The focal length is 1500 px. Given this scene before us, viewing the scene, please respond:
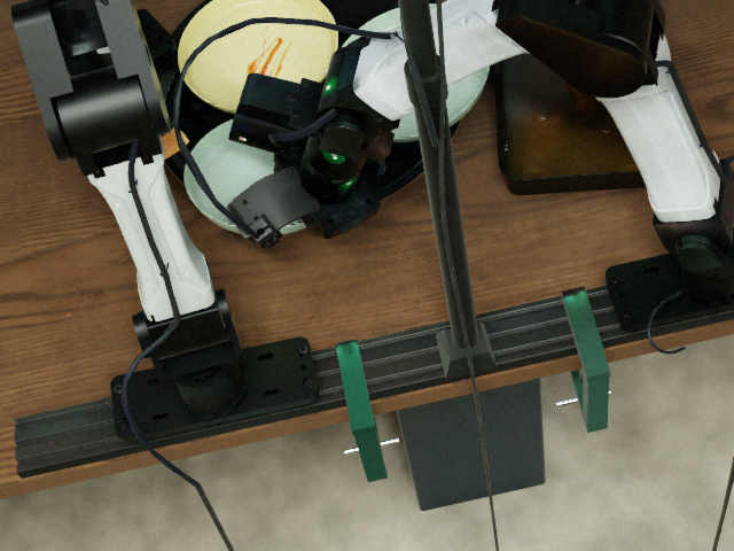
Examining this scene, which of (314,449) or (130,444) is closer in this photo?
(130,444)

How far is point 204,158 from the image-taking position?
163.3 centimetres

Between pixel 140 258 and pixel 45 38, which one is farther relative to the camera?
pixel 140 258

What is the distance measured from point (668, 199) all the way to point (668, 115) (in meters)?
0.113

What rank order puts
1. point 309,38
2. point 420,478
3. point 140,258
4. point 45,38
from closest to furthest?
point 45,38
point 140,258
point 309,38
point 420,478

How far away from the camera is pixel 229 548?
157.0 centimetres

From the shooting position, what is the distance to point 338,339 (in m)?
1.522

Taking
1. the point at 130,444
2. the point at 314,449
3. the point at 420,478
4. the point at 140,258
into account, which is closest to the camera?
the point at 140,258

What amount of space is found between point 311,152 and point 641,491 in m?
1.008

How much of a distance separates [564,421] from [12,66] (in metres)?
0.983

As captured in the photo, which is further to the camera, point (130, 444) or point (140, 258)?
point (130, 444)

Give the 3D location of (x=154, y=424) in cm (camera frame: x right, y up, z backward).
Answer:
(-20.5, -14.3, -144.9)

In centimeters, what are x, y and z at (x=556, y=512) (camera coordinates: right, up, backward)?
(27.6, -34.4, -218.2)

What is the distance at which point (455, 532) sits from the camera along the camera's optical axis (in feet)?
7.168

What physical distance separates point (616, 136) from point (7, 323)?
0.674m

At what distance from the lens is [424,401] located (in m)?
1.497

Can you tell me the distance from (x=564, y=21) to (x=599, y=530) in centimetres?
118.6

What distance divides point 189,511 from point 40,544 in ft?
0.753

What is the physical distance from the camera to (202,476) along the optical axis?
7.479 ft

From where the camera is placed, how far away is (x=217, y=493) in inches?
89.08

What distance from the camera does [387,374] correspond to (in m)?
1.476

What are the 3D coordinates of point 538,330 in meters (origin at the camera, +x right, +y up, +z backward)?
(0.170, -0.054, -1.487)

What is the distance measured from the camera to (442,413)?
76.66 inches
